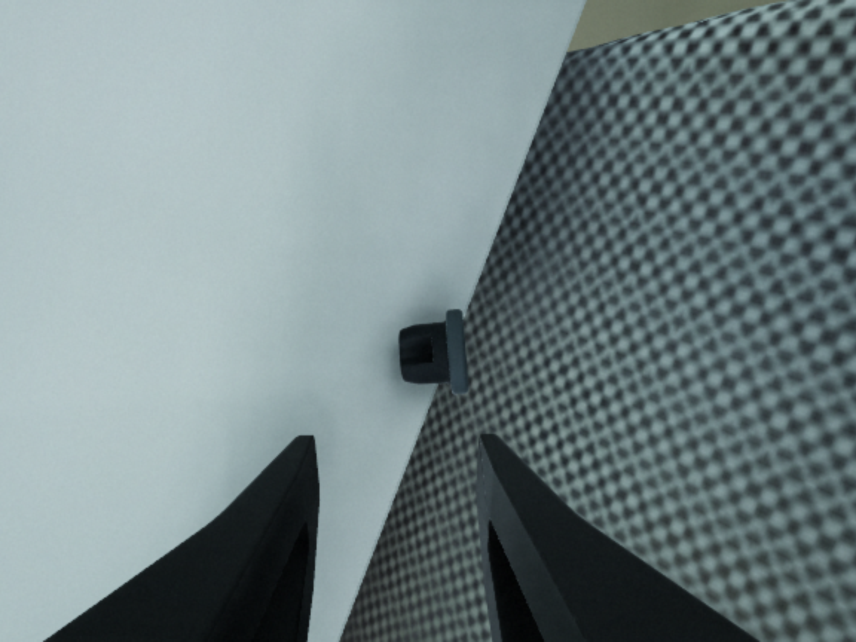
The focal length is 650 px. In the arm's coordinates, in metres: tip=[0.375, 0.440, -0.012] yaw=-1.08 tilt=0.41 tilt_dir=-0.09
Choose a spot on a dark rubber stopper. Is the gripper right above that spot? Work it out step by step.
Dark rubber stopper: pixel (418, 348)
Spot straight below the gripper: (360, 401)
Gap right in the image ~ 0.012 m
Gap up in the image ~ 0.014 m
Image right, in the arm's axes = (cos(yaw), sin(yaw)) = (cos(-1.08), sin(-1.08)) = (0.471, -0.882)
Image up, in the arm's axes = (-sin(yaw), cos(yaw)) = (0.882, 0.471)
Move = gap right * image right + gap up * image up = 0.012 * (0.471, -0.882) + 0.014 * (0.882, 0.471) = (0.018, -0.004) m
New position = tip + move = (0.375, 0.440) + (0.018, -0.004) = (0.393, 0.436) m
Length of the move = sqrt(0.018**2 + (-0.004)**2) = 0.018 m
Lined up (within 0.02 m)? 0.018 < 0.02, so yes
